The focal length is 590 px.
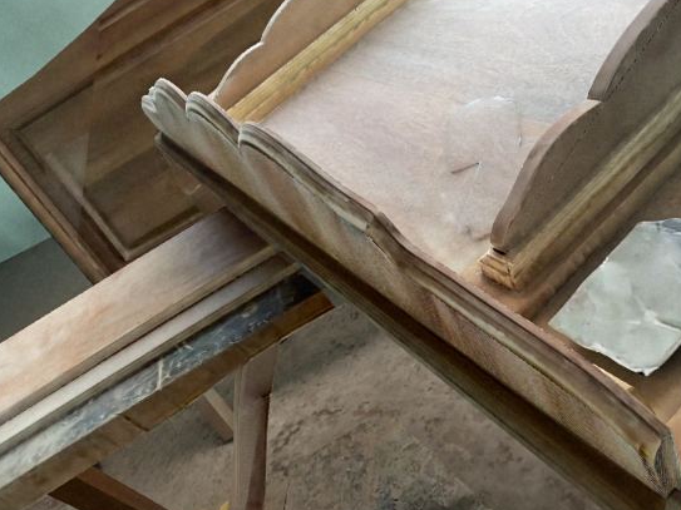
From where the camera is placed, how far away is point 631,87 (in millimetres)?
418

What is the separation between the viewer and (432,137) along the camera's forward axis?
0.655 m

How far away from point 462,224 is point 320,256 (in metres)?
0.140

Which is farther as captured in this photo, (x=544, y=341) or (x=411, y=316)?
(x=411, y=316)

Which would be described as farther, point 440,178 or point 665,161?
point 440,178

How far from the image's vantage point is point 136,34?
1.395m

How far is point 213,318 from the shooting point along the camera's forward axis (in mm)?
679

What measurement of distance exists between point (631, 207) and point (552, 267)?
0.082m

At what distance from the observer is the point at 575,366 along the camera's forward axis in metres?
0.260

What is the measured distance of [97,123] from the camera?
1459 millimetres

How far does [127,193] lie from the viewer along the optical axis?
4.950ft

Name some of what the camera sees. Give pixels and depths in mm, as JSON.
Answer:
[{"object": "wooden batten", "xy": [10, 434], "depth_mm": 716}]

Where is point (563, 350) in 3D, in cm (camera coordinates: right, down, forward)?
(10.6, 4.5, 26.7)

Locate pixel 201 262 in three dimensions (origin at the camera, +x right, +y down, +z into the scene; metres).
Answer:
(-0.165, 0.011, 0.745)

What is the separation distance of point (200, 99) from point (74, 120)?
3.285 ft

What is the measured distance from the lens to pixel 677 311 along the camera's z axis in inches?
13.02

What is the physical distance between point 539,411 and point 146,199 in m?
1.333

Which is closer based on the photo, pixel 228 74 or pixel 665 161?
pixel 665 161
